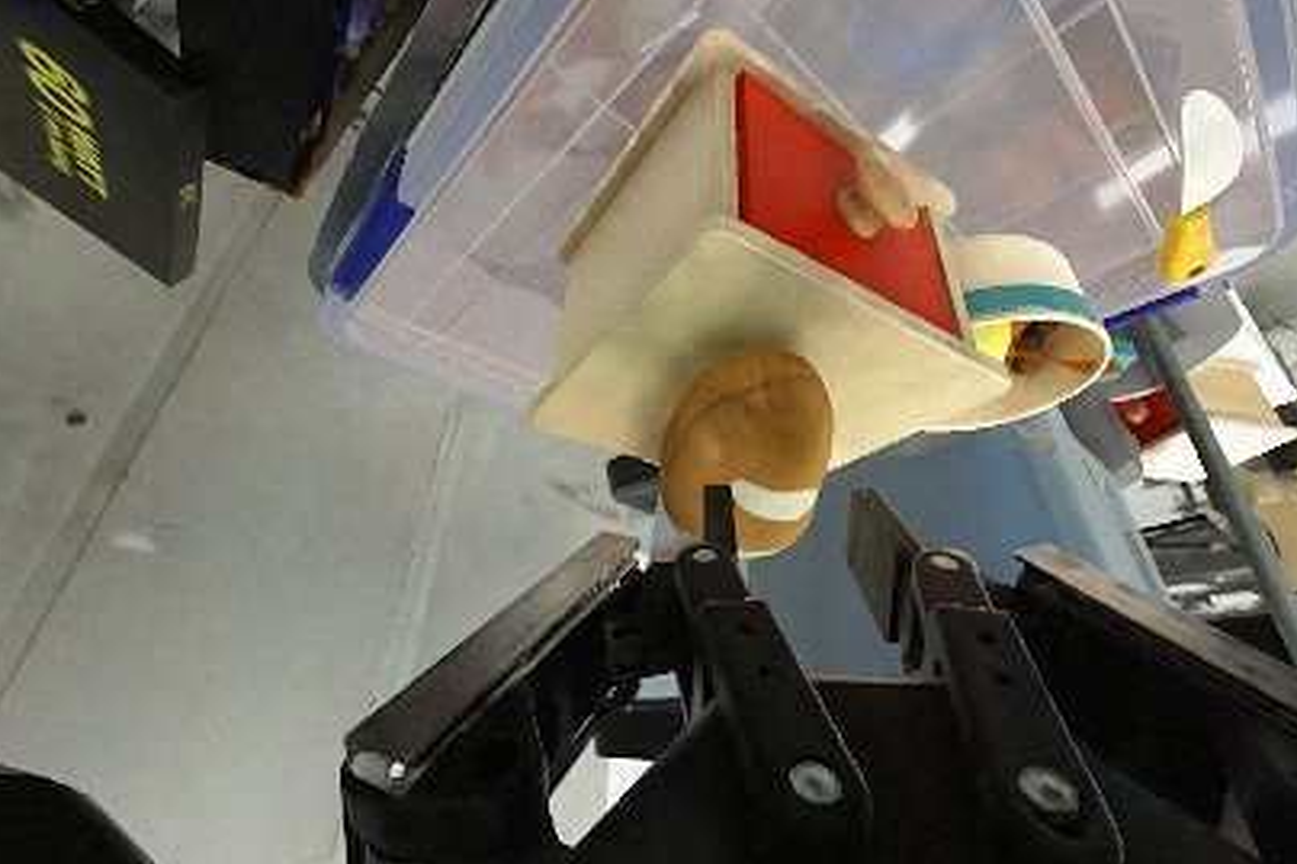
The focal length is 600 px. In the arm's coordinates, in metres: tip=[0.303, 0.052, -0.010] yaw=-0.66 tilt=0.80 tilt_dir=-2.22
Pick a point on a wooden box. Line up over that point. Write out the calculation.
Wooden box: at (678, 232)
Where the gripper would land: (780, 415)
Gap right in the image ~ -0.032 m
Gap up in the image ~ 0.015 m
Image right, in the arm's axes = (cos(yaw), sin(yaw)) = (cos(-0.66), sin(-0.66)) = (0.790, -0.613)
Image up, in the arm's axes = (-sin(yaw), cos(yaw)) = (0.613, 0.790)
Move = gap right * image right + gap up * image up = -0.032 * (0.790, -0.613) + 0.015 * (0.613, 0.790) = (-0.016, 0.031) m
Goal = tip + move = (0.303, 0.052) + (-0.016, 0.031) = (0.287, 0.083) m
Distance to move = sqrt((-0.016)**2 + 0.031**2) = 0.035 m
Lined up to begin with (within 0.02 m)? 0.035 >= 0.02, so no
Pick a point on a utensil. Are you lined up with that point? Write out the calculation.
Utensil: at (1189, 258)
Where the gripper would land: (780, 415)
Gap right in the image ~ 0.233 m
Gap up in the image ~ -0.066 m (measured parallel to the ground, though from here the point appears above the landing spot)
Image right, in the arm's axes = (cos(yaw), sin(yaw)) = (cos(-0.66), sin(-0.66)) = (0.790, -0.613)
Image up, in the arm's axes = (-sin(yaw), cos(yaw)) = (0.613, 0.790)
Move = gap right * image right + gap up * image up = 0.233 * (0.790, -0.613) + (-0.066) * (0.613, 0.790) = (0.144, -0.195) m
Goal = tip + move = (0.303, 0.052) + (0.144, -0.195) = (0.447, -0.143) m
Distance to move = sqrt(0.144**2 + (-0.195)**2) = 0.242 m
Lined up (within 0.02 m)? 0.242 >= 0.02, so no
